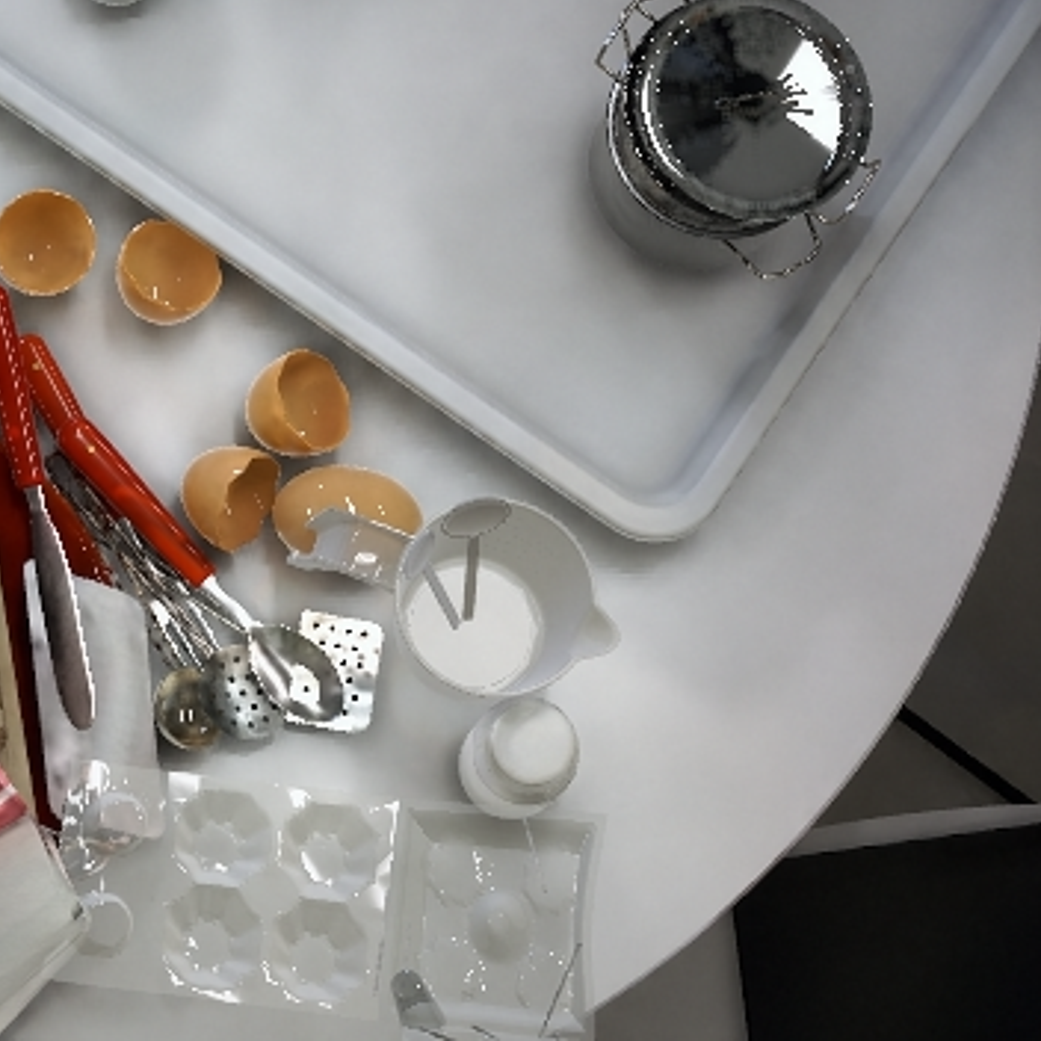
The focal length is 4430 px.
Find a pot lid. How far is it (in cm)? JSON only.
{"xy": [749, 93], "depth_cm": 183.7}
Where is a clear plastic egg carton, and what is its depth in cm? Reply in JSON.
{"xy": [474, 930], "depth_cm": 184.4}
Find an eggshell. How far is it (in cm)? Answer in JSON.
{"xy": [39, 229], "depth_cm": 191.0}
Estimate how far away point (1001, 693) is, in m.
2.644
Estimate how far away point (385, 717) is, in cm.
188.3
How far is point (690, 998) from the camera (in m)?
2.179
